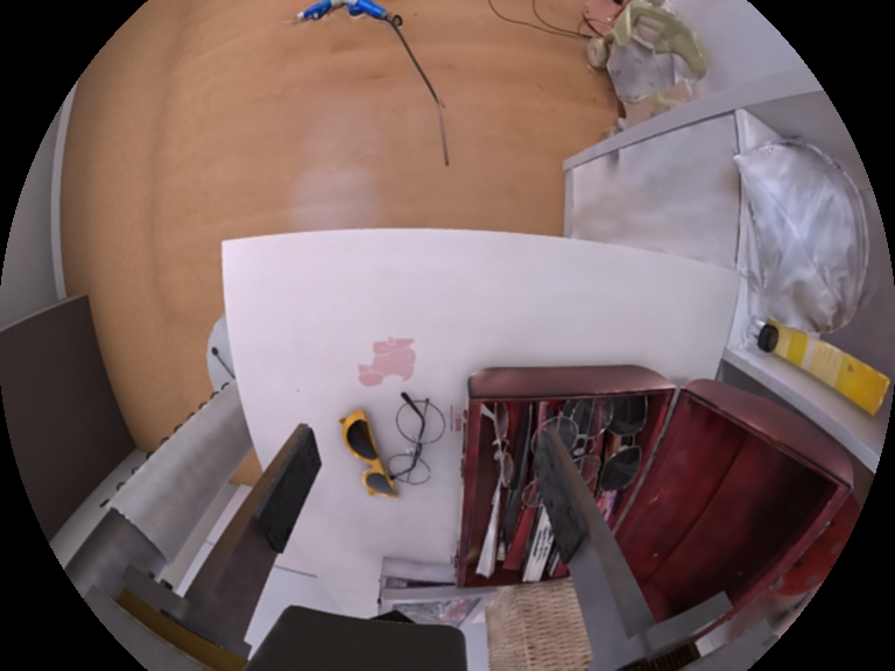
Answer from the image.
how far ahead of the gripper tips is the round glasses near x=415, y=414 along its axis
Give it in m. Something like 0.170 meters.
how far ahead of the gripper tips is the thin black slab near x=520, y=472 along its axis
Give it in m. Something like 0.153 meters.
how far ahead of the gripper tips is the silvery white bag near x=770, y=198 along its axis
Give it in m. Something like 0.137 meters.
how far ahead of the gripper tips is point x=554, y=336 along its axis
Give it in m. Something like 0.183 meters.
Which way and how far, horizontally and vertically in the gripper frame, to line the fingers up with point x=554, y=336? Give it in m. In gripper coordinates, pointing the fingers straight at point x=554, y=336 calls for a shift of 0.117 meters right and 0.014 meters down.
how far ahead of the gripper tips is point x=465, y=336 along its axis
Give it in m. Something like 0.182 meters.
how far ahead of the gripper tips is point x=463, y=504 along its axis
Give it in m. Something like 0.122 meters.
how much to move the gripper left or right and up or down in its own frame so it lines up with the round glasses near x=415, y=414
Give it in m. It's 0.024 meters left and 0.096 meters down in the gripper's frame.
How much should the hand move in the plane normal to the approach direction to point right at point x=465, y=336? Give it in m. To line the gripper up with point x=465, y=336 in its own frame, it should move 0.027 meters right and 0.014 meters down.
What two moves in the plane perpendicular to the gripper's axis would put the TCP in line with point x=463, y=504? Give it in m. To center point x=463, y=504 on the tool axis, the gripper moves 0.027 meters right and 0.186 meters down.
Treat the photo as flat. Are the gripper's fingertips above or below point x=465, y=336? In the photo, the gripper's fingertips are below point x=465, y=336.
